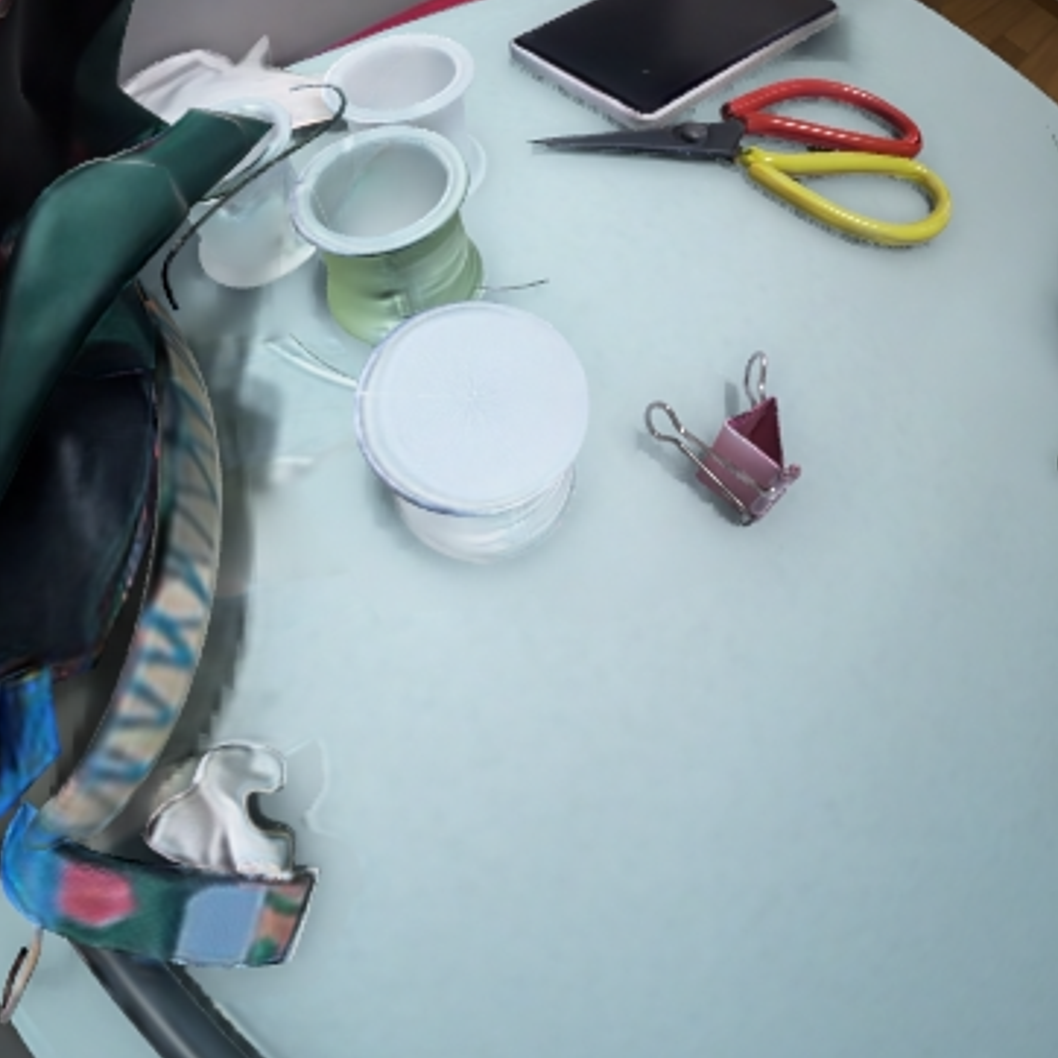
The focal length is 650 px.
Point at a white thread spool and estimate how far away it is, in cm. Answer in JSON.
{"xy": [469, 396], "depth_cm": 13.3}
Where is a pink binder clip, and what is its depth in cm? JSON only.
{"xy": [749, 448], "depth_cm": 13.5}
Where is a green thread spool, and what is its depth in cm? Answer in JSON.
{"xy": [349, 188], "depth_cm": 18.1}
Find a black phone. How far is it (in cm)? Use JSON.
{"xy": [732, 27], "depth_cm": 22.6}
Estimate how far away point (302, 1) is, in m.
0.240
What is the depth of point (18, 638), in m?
0.115
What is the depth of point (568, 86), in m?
0.226
